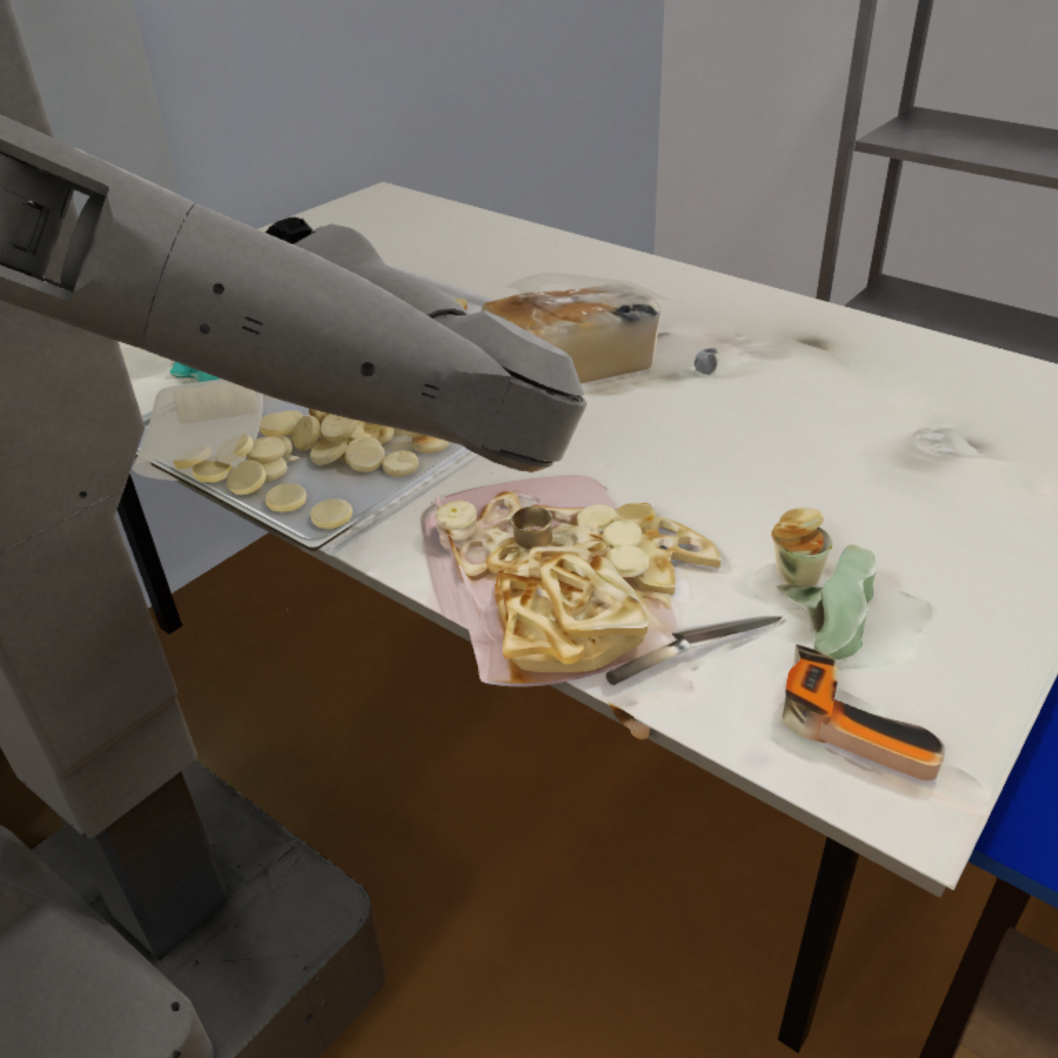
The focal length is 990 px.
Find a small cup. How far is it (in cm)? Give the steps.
Position in the image: (790, 537)
Edges: (798, 508), (808, 586)
Apparent span = sqrt((808 - 798)**2 + (586 - 508)**2) = 79 px
Real span ~ 9.6 cm
Depth = focal length * real span / apparent span = 990 * 9.6 / 79 = 120.3 cm
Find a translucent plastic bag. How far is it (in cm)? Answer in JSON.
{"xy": [178, 408], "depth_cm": 143.9}
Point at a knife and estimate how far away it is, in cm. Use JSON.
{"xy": [612, 677], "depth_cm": 106.2}
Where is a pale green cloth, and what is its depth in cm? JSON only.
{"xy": [854, 572], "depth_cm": 114.4}
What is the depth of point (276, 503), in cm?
132.0
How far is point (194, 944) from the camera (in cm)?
139.1
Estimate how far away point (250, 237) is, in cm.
71.0
